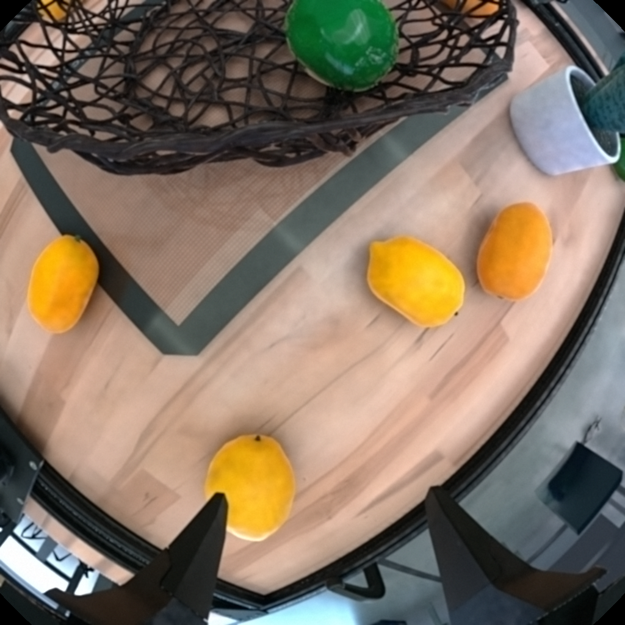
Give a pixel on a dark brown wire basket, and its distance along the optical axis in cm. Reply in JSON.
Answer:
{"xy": [225, 144], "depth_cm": 7.0}

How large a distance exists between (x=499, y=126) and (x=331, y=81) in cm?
17.5

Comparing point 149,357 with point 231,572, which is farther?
point 231,572

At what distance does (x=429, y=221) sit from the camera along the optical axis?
19.5cm

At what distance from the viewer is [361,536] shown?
0.242m

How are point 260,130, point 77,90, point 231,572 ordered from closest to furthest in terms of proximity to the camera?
point 260,130 → point 77,90 → point 231,572

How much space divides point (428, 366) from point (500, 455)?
0.140m

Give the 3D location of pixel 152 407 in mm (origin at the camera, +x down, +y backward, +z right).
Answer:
(73, -192, -123)

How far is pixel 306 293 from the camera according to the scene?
0.193 meters

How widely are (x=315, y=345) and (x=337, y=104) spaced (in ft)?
0.560

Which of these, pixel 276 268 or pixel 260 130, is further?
pixel 276 268

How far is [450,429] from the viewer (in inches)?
9.03

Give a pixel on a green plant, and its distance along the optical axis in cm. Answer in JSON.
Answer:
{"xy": [556, 126], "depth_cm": 14.1}

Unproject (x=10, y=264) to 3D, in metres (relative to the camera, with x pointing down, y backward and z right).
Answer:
(-0.043, -0.154, -0.271)

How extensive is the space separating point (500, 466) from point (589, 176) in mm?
1799

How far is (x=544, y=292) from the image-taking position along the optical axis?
22.1 cm

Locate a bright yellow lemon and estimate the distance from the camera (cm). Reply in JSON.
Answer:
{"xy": [257, 502], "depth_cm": 15.0}

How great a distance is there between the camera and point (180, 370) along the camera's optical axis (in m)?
0.191

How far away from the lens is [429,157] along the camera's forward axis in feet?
0.613

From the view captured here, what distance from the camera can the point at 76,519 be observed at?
19.5 cm

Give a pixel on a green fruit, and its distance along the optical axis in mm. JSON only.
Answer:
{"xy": [366, 50], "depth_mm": 108}

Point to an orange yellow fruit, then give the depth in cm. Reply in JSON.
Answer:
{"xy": [52, 307], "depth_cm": 12.6}
